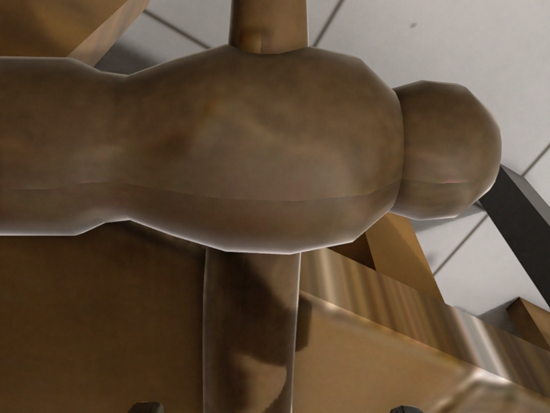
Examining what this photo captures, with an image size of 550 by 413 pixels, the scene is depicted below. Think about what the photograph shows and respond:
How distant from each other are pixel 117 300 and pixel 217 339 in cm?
2.8

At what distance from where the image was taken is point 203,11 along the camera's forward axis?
510mm

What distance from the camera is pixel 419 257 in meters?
0.279

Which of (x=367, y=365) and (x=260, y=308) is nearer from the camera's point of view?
(x=260, y=308)

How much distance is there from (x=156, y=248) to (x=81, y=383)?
46 mm

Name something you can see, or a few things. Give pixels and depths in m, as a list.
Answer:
- rusty ball peen hammer (289, 167): 0.072 m

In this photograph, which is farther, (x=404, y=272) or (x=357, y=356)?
(x=404, y=272)

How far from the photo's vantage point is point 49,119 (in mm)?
73

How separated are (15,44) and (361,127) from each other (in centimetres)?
20.3

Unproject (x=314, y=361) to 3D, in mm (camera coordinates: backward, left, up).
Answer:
(-129, -9, -37)

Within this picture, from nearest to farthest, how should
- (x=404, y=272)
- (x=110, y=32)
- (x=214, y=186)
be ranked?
(x=214, y=186)
(x=404, y=272)
(x=110, y=32)

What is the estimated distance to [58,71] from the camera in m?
0.077

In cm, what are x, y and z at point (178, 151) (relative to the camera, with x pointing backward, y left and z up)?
(-7.3, 1.3, 0.7)

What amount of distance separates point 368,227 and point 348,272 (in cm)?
5.3

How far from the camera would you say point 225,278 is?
9.6cm

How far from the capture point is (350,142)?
0.241 ft

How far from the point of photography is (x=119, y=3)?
0.340 metres

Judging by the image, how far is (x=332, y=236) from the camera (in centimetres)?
8.1
